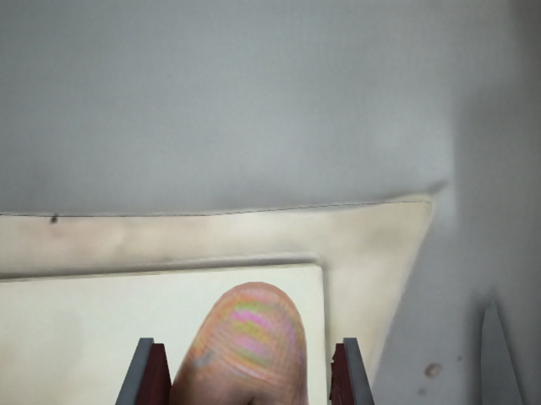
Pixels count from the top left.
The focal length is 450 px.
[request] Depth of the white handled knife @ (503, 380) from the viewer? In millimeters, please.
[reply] roughly 251mm
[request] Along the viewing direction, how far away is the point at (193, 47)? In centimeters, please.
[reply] roughly 24.9cm
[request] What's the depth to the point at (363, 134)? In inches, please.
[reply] roughly 9.9in
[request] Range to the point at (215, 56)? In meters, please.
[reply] roughly 0.249m
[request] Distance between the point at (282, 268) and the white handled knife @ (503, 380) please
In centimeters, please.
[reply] roughly 13.8cm
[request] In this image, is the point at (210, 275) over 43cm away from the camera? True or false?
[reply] false
